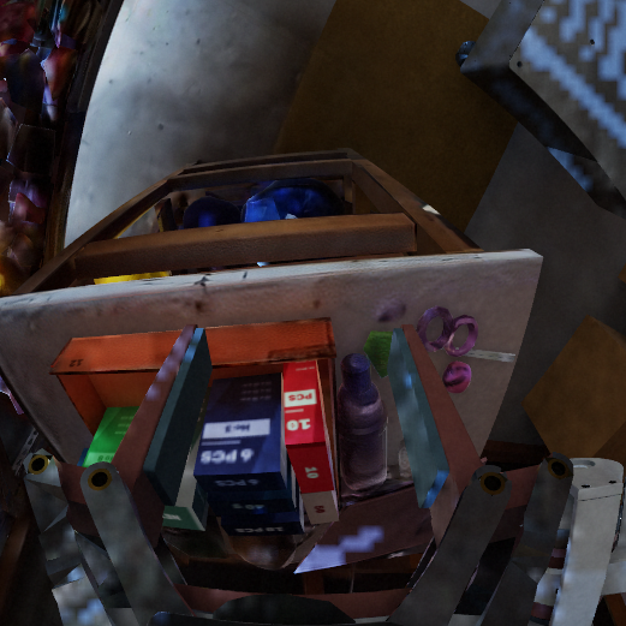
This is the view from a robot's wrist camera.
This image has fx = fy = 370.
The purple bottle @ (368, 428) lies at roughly 26.9 cm from the camera.
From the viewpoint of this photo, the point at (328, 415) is 29.9 cm away.
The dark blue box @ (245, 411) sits 24.0 cm from the camera.
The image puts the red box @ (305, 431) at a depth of 19.0 cm.
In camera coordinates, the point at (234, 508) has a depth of 21.0 cm.
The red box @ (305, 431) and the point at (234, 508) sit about 8.0 cm from each other.
